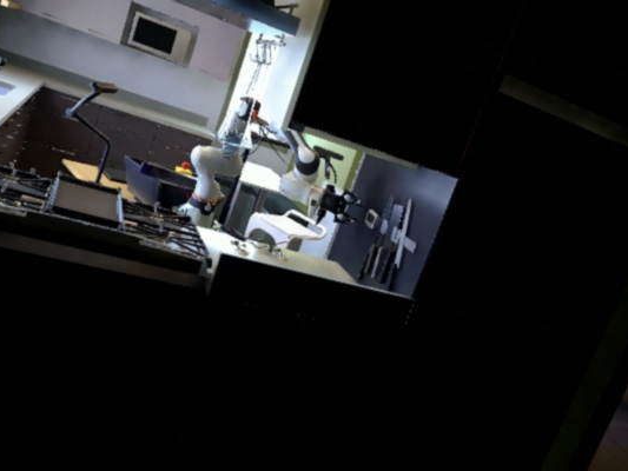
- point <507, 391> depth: 2.4 metres.
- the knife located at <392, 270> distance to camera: 2.3 metres.
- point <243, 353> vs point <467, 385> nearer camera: Point <243, 353>.
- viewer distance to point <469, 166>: 2.1 metres.
